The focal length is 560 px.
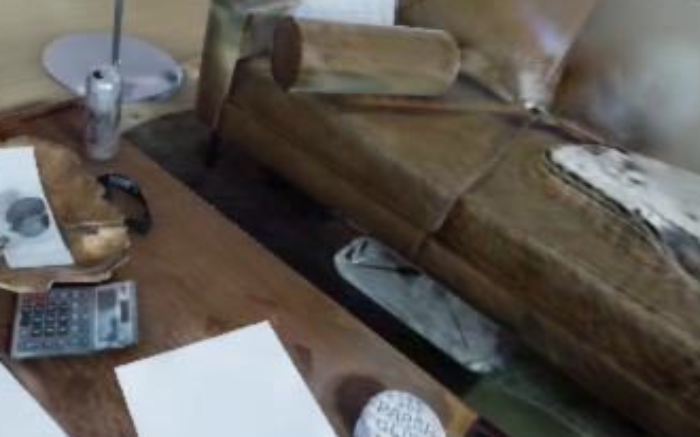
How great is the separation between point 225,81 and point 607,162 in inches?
37.89

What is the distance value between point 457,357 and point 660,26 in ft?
3.182

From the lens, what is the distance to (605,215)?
1.350 m

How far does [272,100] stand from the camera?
54.12 inches

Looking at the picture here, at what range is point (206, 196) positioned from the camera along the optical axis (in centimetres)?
156.1

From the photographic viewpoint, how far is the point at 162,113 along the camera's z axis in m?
1.786

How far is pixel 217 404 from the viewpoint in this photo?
2.227 ft

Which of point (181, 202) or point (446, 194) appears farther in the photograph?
point (446, 194)

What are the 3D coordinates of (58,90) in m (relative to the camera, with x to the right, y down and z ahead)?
(-0.936, -0.412, 1.711)

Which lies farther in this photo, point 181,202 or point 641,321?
point 641,321

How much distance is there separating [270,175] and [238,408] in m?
1.117

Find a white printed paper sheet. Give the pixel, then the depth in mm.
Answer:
(270, 429), 679 mm

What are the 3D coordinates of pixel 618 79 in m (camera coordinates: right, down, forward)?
(0.696, -0.365, 1.505)

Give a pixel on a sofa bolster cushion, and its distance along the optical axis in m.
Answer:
(408,73), 1.366 m

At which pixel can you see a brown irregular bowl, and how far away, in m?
[79,217], 0.792 m

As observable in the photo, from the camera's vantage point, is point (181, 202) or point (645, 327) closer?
point (181, 202)

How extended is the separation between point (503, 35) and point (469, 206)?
1.996 feet

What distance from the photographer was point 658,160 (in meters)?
1.536

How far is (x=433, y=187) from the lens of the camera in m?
1.247

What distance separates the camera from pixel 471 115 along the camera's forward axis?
60.71 inches

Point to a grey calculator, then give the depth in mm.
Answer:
[73,323], 675 mm
